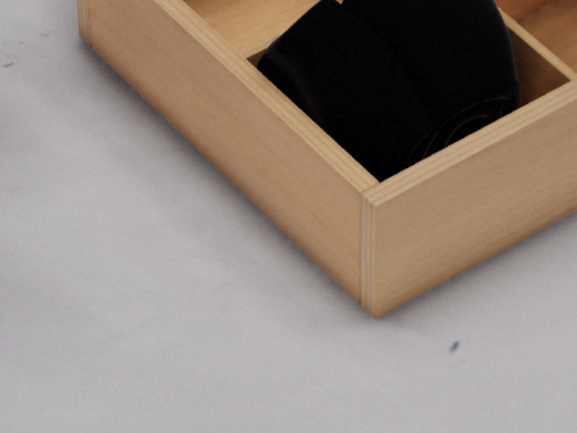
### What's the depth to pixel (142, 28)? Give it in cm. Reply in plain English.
Along the camera's viewing axis, pixel (142, 28) is 115.1 cm out.

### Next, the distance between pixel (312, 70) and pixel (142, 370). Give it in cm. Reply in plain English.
distance from pixel (312, 70) to pixel (142, 370) is roughly 10.1 cm

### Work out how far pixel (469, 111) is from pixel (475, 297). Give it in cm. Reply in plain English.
A string stretched from pixel (469, 111) to pixel (475, 297) would measure 5.6 cm.

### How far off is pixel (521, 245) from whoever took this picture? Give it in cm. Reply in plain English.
From where the picture was taken, pixel (521, 245) is about 112.7 cm away.

